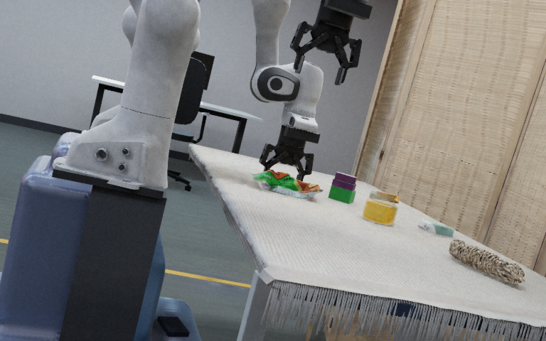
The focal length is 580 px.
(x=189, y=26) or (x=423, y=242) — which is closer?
(x=189, y=26)

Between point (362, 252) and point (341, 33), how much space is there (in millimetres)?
457

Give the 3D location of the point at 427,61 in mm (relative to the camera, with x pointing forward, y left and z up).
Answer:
(2235, -593, 418)

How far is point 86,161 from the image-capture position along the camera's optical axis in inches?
43.42

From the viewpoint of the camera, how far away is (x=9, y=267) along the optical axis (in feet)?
4.162

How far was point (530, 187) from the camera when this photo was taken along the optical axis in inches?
68.61

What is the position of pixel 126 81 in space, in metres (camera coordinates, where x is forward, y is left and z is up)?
(1.125, 0.282, 0.172)

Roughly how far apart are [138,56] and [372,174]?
1.515 metres

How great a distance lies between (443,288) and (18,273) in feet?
2.926

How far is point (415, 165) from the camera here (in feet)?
7.278

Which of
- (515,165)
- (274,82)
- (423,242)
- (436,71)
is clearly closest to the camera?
(423,242)

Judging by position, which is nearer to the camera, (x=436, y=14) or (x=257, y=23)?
(x=257, y=23)

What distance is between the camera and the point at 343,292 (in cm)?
83.6

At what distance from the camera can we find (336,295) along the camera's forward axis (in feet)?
2.738

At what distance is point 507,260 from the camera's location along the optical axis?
139.7 centimetres

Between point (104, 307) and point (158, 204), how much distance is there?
23.2 centimetres

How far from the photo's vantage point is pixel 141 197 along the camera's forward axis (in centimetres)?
111.9
